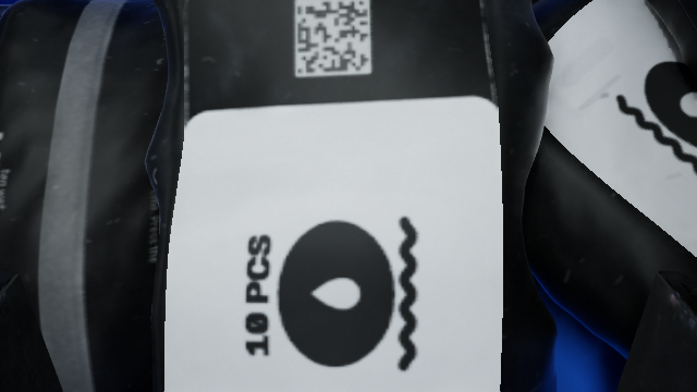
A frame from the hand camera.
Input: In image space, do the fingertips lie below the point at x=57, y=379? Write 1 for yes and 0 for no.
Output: 0
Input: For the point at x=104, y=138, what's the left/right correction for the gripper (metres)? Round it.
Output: 0.05 metres left
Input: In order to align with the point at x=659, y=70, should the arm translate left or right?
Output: Right
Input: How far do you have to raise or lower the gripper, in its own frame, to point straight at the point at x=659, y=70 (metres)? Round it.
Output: 0.03 metres up
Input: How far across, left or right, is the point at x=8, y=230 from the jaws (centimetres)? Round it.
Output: 7 centimetres left
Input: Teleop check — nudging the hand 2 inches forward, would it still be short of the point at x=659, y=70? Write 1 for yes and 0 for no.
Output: 0
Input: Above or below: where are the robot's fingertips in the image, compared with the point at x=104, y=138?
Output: Below
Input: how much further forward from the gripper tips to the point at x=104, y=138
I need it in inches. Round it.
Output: 1 inch
